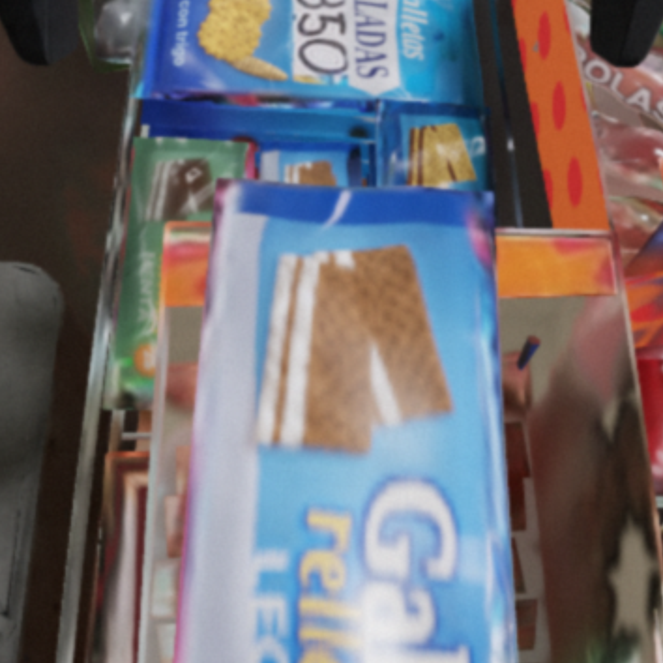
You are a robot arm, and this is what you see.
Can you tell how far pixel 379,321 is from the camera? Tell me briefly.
112 millimeters or so.

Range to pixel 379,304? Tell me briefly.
Depth: 113 millimeters.

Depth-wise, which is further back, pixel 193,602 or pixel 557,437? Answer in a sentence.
The farther one is pixel 557,437.

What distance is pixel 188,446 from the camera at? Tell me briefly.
About 270 millimeters.

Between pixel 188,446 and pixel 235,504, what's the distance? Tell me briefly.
About 170 millimeters apart.

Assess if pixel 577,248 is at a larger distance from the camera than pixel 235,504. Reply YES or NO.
YES

